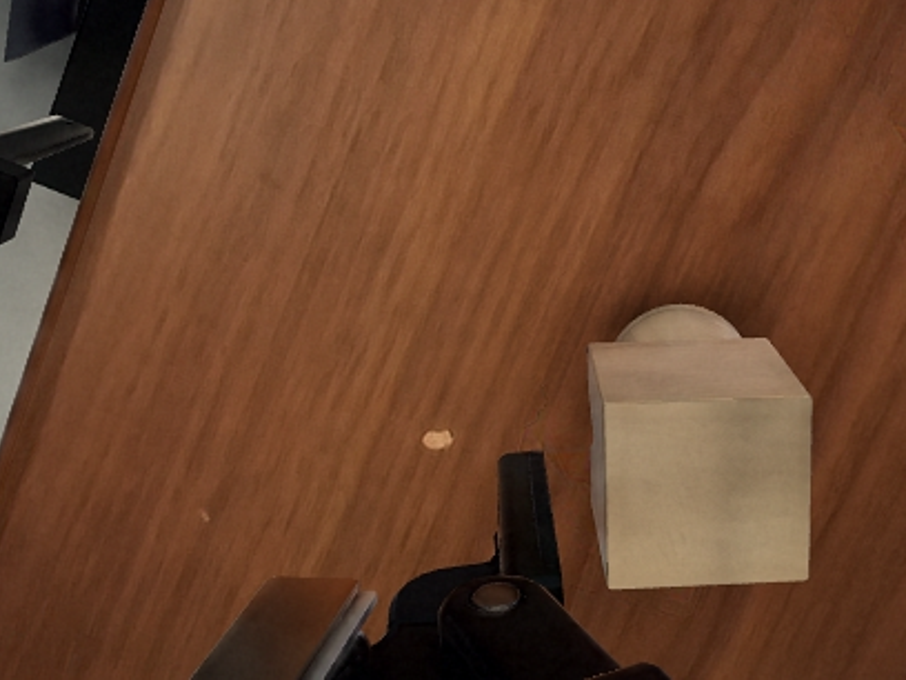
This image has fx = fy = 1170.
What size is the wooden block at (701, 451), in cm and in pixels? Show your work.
Real span ≈ 3.9 cm
Endpoints: (698, 340), (705, 584)
Span in pixels = √((705 - 698)² + (584 - 340)²) = 244 px
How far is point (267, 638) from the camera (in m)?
0.105
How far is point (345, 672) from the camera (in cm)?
10.6
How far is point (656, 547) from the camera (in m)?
0.171
